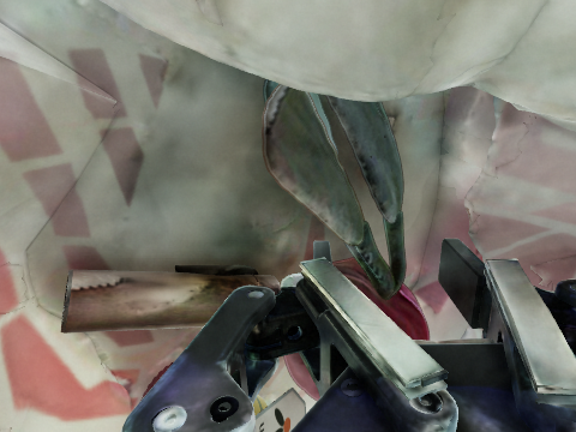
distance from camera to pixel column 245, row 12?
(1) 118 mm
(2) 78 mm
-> 2
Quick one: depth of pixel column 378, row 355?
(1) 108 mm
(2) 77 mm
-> 2
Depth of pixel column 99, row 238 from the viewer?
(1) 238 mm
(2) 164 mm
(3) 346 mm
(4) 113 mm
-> 2
